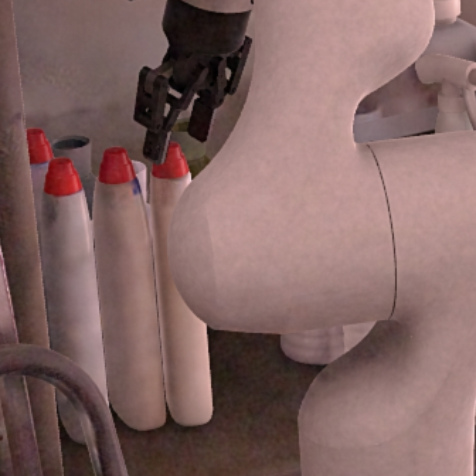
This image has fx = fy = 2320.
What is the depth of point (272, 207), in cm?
138.0
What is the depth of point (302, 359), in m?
2.283
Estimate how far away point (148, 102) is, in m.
2.042
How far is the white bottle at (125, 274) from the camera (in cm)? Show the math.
True size ≈ 23.9 cm
Edge pixels: (117, 184), (139, 430)
Size in the image = √((139 − 117)² + (430 − 184)²) = 247 px
Depth = focal length × true size / size in the image = 2320 × 23.9 / 247 = 224.5 cm
